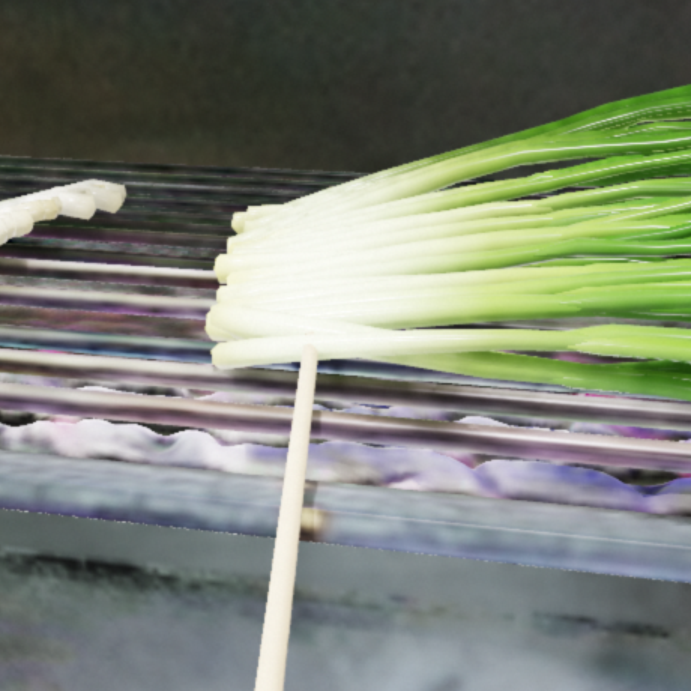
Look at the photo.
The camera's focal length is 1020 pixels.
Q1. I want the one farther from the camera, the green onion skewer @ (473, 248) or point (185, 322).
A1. point (185, 322)

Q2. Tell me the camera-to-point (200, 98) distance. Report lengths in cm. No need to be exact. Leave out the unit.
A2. 67

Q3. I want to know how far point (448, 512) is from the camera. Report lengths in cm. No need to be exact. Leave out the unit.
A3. 18

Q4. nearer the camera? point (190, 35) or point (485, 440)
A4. point (485, 440)

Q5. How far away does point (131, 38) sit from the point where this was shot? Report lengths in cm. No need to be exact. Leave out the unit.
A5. 66

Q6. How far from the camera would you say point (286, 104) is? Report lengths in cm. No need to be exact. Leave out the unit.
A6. 66

